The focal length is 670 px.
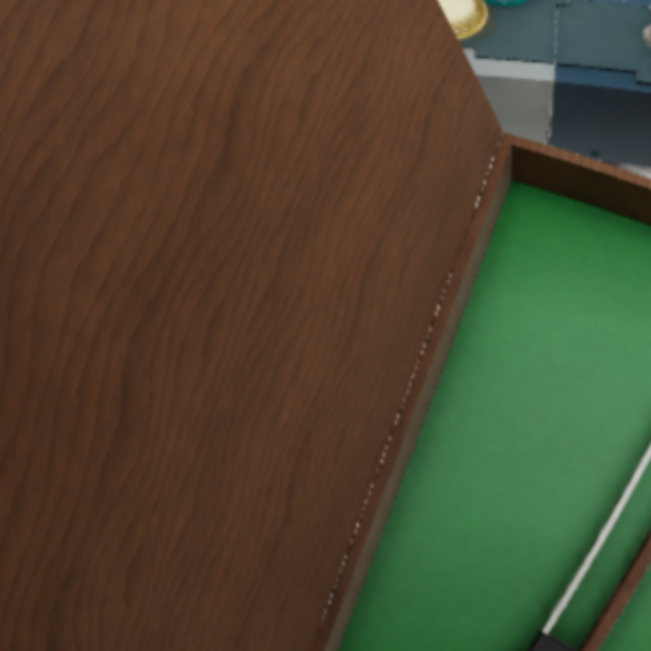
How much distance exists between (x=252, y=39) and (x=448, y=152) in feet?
0.36

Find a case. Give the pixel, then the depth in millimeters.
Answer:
(158, 329), 145 millimeters

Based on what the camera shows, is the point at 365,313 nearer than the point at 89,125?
No

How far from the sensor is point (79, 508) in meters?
0.14

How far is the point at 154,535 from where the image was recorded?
158 mm

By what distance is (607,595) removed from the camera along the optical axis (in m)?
0.25

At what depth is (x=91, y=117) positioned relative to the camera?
0.12m

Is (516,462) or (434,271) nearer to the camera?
(434,271)

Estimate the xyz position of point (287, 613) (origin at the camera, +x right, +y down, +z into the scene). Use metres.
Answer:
(-0.015, 0.101, 0.222)

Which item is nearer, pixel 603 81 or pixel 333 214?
pixel 333 214

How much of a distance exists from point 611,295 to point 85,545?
9.40 inches

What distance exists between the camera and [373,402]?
23.8cm

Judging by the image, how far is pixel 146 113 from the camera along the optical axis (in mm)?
128

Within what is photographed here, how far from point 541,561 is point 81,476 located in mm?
204

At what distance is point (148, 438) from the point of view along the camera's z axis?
150 millimetres

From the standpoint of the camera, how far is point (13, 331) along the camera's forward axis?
0.376 ft

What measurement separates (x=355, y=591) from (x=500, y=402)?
4.06 inches

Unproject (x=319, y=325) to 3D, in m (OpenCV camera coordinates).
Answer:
(-0.002, 0.000, 0.198)
